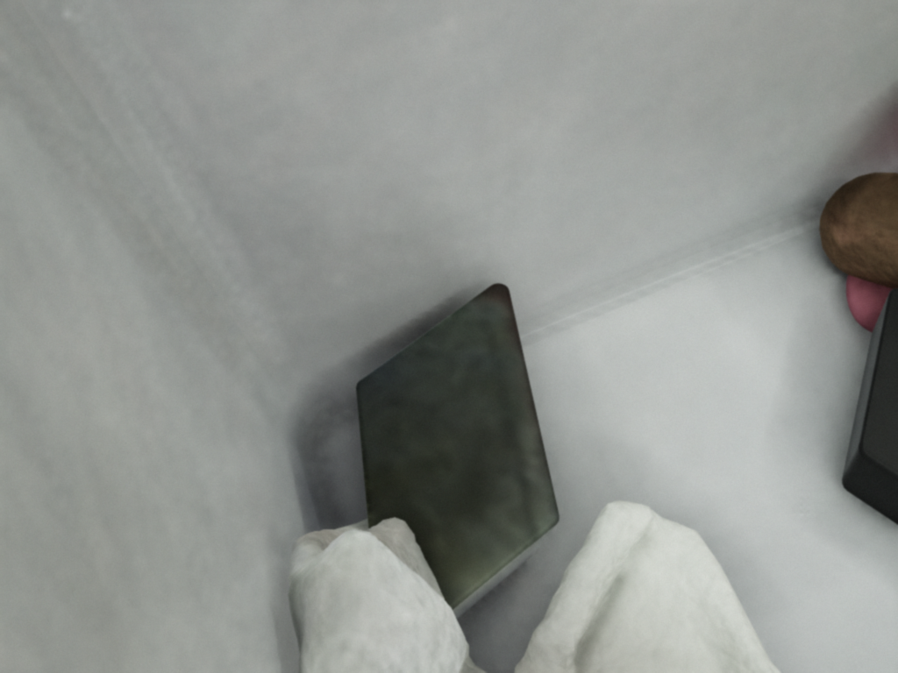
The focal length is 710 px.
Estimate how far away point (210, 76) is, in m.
0.099
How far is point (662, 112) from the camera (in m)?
0.147
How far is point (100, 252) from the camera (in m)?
0.086
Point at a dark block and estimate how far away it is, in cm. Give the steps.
Pixel: (480, 416)
Endpoints: (422, 334), (481, 598)
Size in the image = √((481 - 422)² + (598 - 334)²) = 271 px
Real size ≈ 5.3 cm
Depth = focal length × real size / size in the image = 710 × 5.3 / 271 = 13.9 cm
